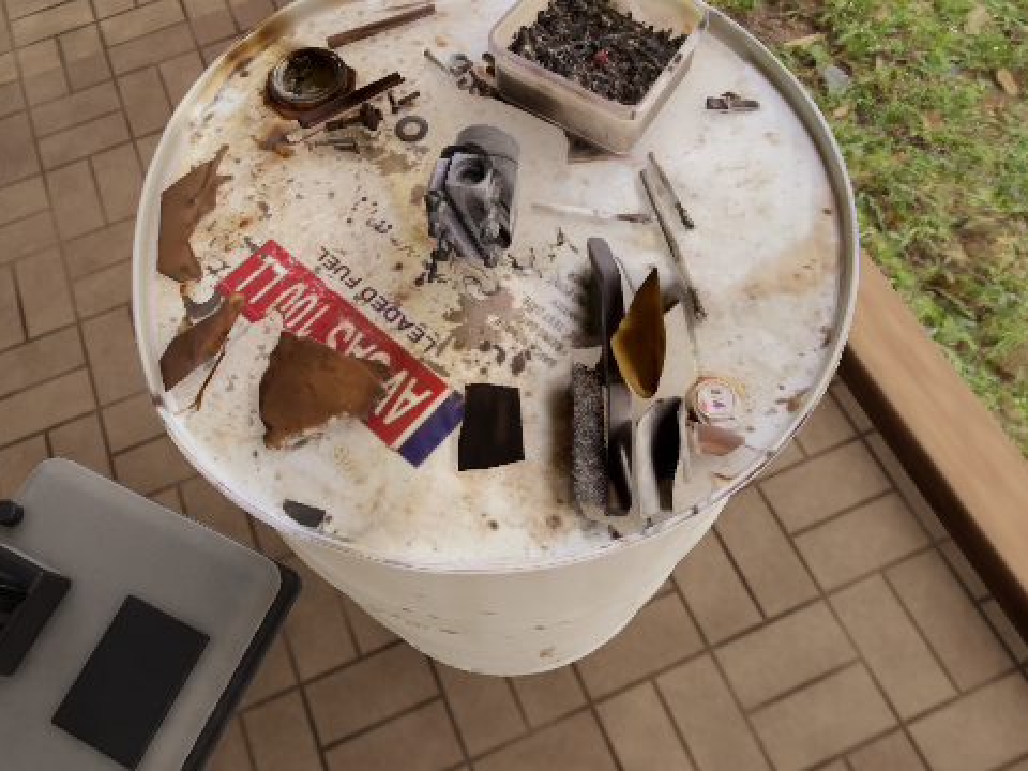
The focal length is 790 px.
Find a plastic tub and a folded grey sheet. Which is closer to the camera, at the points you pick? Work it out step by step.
Plastic tub: at (547, 101), depth: about 66.3 cm
Folded grey sheet: at (662, 450), depth: about 54.9 cm
Compare the depths: 54.9 < 66.3
Closer to the camera: folded grey sheet
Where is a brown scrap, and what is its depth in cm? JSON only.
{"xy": [195, 195], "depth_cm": 67.2}
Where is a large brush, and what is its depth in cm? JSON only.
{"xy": [596, 455], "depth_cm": 54.4}
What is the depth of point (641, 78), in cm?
67.4
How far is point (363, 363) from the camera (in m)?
0.59
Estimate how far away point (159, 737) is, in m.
1.12
